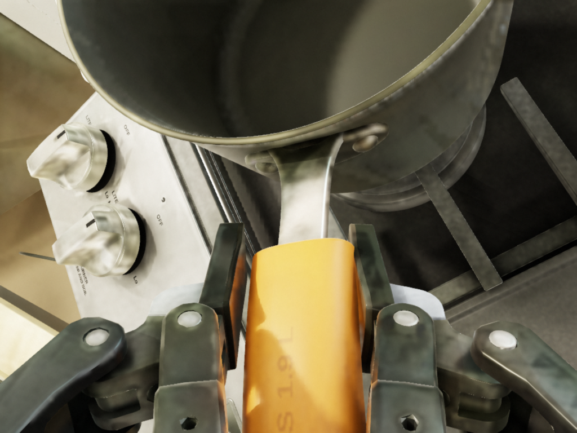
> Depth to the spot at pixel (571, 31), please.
The spot at pixel (571, 31) sits about 0.331 meters away.
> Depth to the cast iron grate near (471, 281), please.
The cast iron grate near (471, 281) sits about 0.296 meters away.
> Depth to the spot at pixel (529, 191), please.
The spot at pixel (529, 191) sits about 0.321 meters away.
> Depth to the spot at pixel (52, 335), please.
The spot at pixel (52, 335) sits about 0.631 meters away.
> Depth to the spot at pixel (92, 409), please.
The spot at pixel (92, 409) sits about 0.115 meters away.
